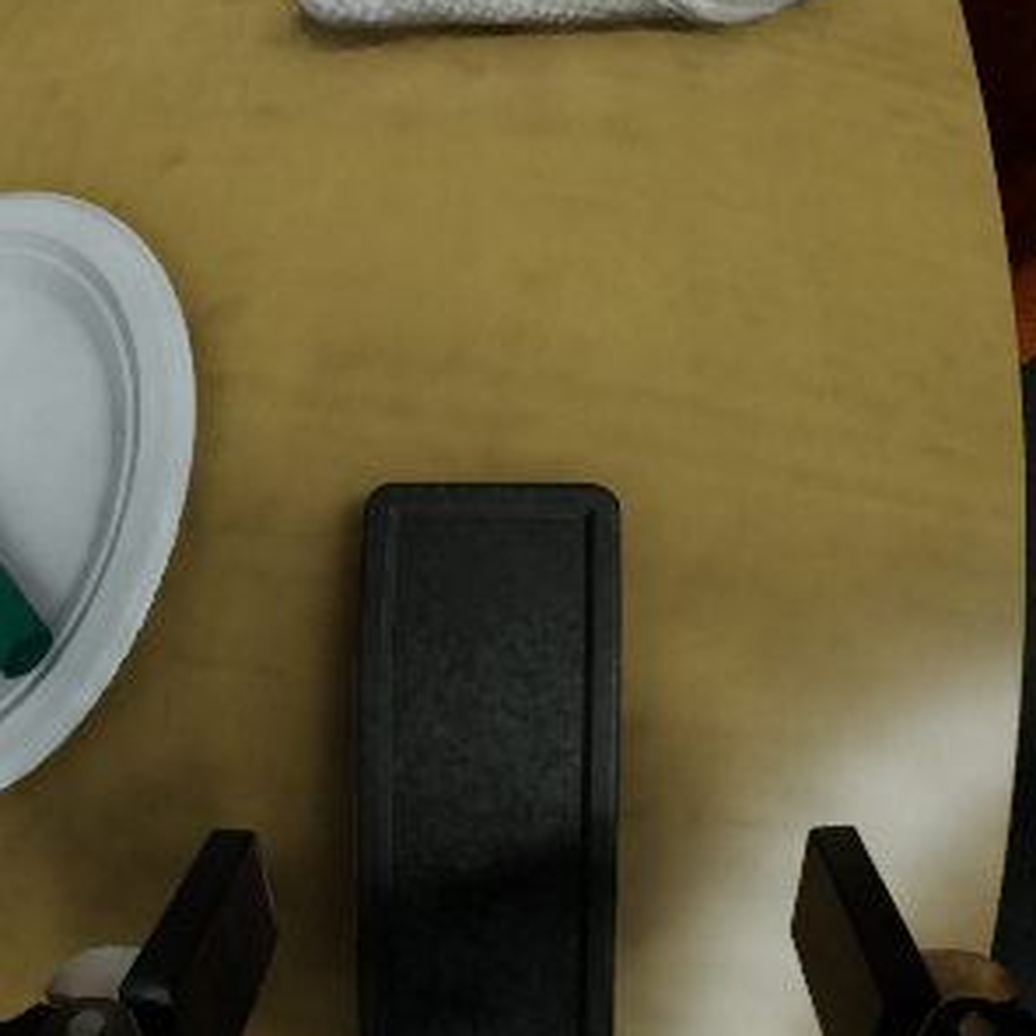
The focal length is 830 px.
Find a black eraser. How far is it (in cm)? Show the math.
Location: (474, 673)
Edge pixels: (353, 803), (618, 803)
Span in pixels = 618 - 353 = 265 px
Physical span: about 5.0 cm
Distance from the camera = focal length * physical span / span in pixels = 830 * 5.0 / 265 = 15.7 cm
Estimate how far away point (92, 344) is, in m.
0.19
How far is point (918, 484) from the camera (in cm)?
18.8
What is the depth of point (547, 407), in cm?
18.7
